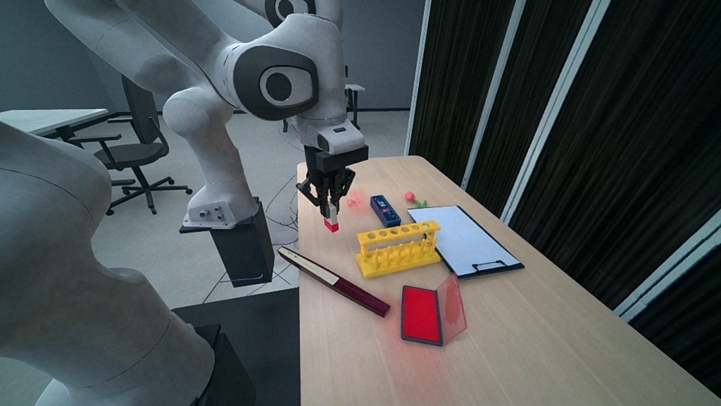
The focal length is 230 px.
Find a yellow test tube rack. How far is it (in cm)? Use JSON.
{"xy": [380, 263], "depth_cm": 59.5}
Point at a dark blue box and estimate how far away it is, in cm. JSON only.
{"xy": [388, 217], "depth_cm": 72.8}
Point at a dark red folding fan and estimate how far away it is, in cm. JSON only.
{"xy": [347, 291], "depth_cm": 51.9}
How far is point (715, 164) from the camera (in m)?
0.580
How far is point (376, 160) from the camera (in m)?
1.231
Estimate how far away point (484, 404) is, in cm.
37.0
